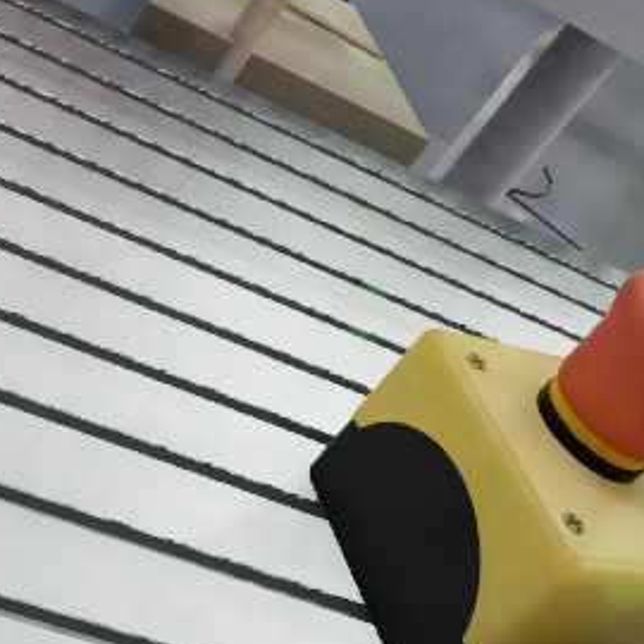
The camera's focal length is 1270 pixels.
Estimate how far from the lens point 208,137 is. Answer in a sentence.
The camera is 18.5 inches from point 208,137.

camera to the emergency stop button located at 518,533 distance pls
Tell me briefly.
Maybe 11.6 inches.

Need to know how much deeper point 237,239 is than point 10,387. Tell me briefly.
4.6 inches behind.

Estimate the depth separation of point 27,13 relative to point 599,463. Tell me briefly.
Around 5.7 inches, I think.

What distance is point 282,275 from the camera at? Tell me briefly.
16.8 inches or so.

Does point 382,621 fall at a range of less than 9 inches from the camera?
No

How long would a straight line from point 237,239 to point 10,387 be? Answer in a sentence.
They're about 5.3 inches apart.

